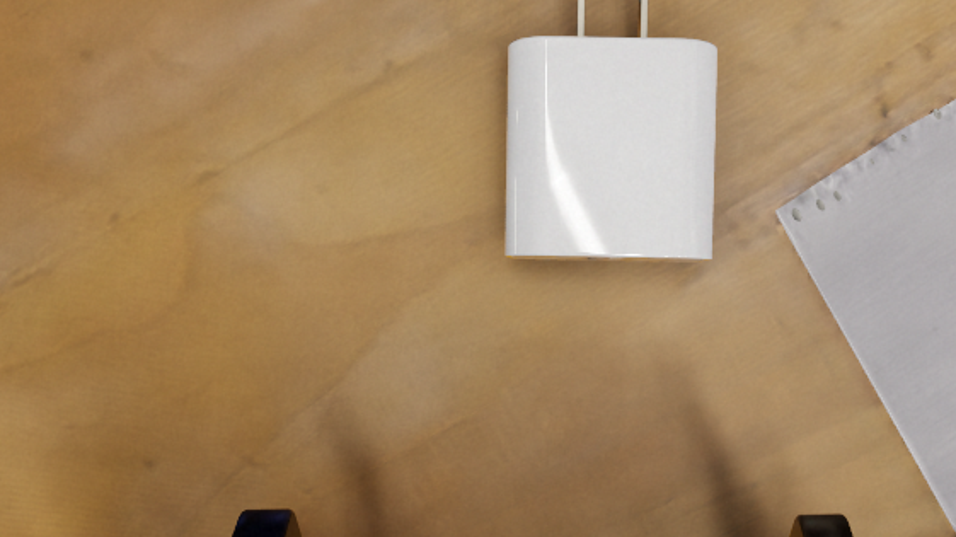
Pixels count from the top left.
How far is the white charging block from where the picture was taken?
6.4 in
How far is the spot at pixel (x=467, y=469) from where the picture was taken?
7.6 in
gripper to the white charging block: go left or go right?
Right
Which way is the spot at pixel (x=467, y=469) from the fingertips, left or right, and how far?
Left 0.7 in
